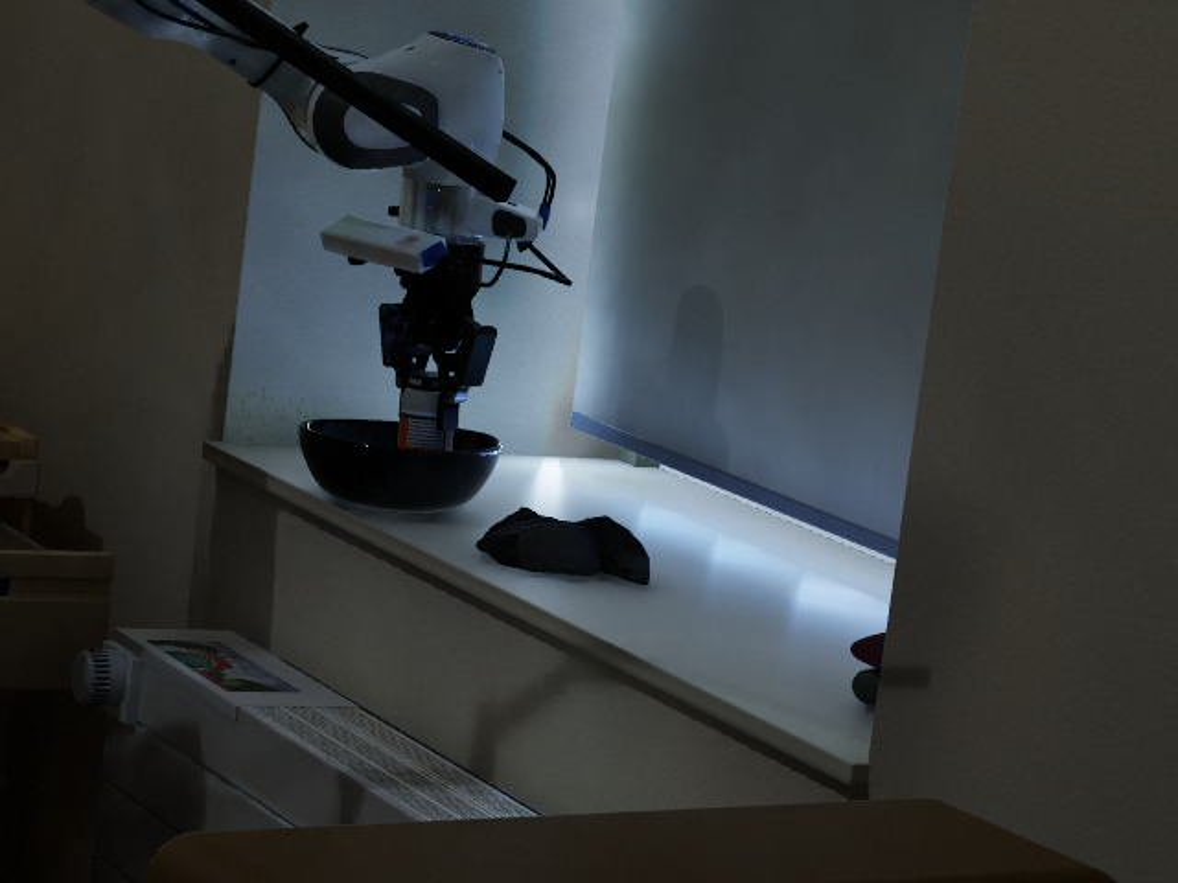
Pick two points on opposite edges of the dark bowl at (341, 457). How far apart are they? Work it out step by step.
Physical size ≈ 16.9 cm
Edges: (304, 457), (489, 477)
Apparent size = √((489 − 304)² + (477 − 457)²) = 186 px
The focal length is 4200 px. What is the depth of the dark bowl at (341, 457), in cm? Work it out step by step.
Depth = focal length × physical size ÷ apparent size = 4200 × 16.9 ÷ 186 = 381.6 cm
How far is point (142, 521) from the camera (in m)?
4.267
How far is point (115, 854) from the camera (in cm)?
397.0
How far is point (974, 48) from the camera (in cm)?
295.1
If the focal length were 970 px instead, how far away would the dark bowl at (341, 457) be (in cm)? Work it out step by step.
Depth = focal length × physical size ÷ apparent size = 970 × 16.9 ÷ 186 = 88.1 cm
